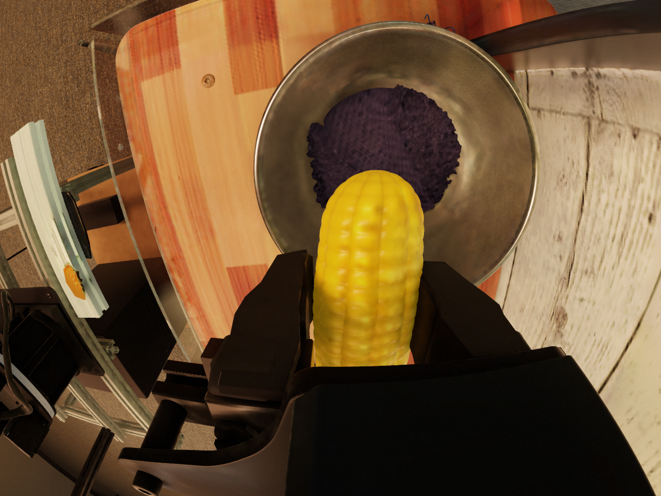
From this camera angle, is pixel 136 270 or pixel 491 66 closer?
pixel 491 66

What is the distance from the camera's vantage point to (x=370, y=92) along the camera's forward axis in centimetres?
13.4

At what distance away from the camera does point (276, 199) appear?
0.119m

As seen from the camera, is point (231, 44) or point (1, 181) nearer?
point (231, 44)

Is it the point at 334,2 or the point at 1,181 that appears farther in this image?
the point at 1,181

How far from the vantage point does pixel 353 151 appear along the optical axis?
0.471ft

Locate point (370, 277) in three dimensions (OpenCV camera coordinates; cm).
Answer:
(0.9, 0.7, 6.8)

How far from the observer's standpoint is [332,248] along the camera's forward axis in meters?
0.070

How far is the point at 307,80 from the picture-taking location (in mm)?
104

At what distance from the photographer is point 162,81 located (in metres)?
0.138

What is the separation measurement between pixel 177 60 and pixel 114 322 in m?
0.425

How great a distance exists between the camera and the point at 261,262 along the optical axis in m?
0.192

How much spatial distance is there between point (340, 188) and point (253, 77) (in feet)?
0.375

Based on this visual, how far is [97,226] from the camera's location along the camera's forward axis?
1.696ft

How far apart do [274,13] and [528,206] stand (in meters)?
0.159

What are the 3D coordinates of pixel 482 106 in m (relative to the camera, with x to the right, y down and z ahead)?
(0.072, -0.066, 0.117)

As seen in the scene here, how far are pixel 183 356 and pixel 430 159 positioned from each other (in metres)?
1.120
